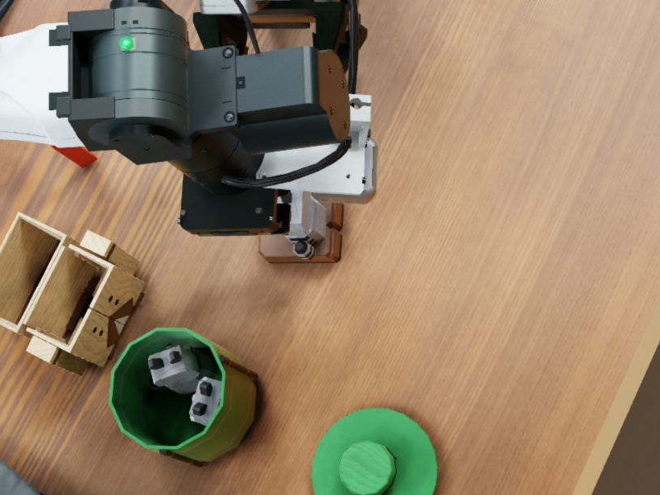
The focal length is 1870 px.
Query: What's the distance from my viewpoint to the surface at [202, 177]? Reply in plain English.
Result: 1.18 m or so.
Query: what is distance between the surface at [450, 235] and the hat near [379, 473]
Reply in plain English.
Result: Best guess: 0.19 m.
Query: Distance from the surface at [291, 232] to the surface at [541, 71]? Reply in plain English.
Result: They're about 0.23 m apart.
